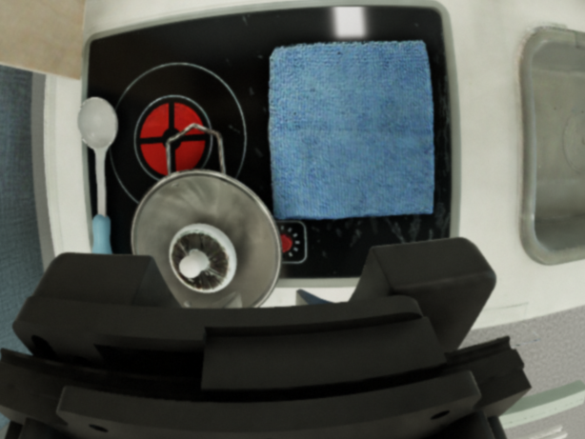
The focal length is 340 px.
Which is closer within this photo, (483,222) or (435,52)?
(435,52)

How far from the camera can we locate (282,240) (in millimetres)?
223

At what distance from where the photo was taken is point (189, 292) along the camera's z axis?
224 mm

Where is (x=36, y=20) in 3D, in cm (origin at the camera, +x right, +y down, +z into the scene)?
(-17.7, -13.0, 15.8)

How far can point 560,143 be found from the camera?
25.4cm

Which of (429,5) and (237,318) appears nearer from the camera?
(237,318)

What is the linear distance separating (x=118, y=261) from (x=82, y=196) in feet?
0.78

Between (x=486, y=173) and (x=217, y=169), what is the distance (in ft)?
0.60

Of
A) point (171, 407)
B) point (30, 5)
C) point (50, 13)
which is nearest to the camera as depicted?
point (171, 407)

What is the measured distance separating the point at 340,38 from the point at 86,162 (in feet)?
0.69

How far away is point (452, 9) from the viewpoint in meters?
0.19

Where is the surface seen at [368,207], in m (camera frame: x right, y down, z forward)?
(0.047, -0.007, 0.208)

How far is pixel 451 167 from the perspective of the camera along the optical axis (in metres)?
0.21

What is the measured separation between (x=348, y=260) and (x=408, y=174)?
0.224 feet

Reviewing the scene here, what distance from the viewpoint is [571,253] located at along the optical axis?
0.685 ft

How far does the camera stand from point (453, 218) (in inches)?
8.37

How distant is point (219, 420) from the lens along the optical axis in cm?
3.1

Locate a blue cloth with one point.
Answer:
[331,165]
